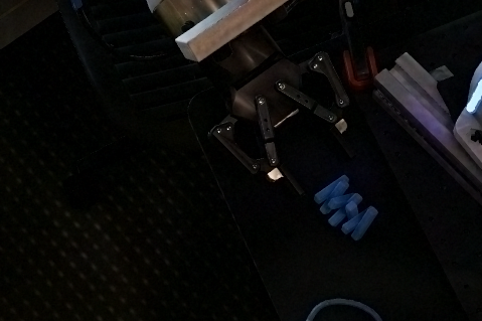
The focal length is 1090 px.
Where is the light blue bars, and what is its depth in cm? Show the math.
Pixel: (362, 224)
Endpoints: (327, 187), (365, 231)
Apparent size = √((365 - 327)² + (231 - 187)²) = 58 px
Physical size ≈ 5.8 cm
Distance from the camera = focal length · physical size / apparent size = 1090 · 5.8 / 58 = 109.0 cm
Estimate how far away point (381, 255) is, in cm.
106.3
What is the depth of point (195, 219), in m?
1.806
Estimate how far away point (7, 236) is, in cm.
181.6
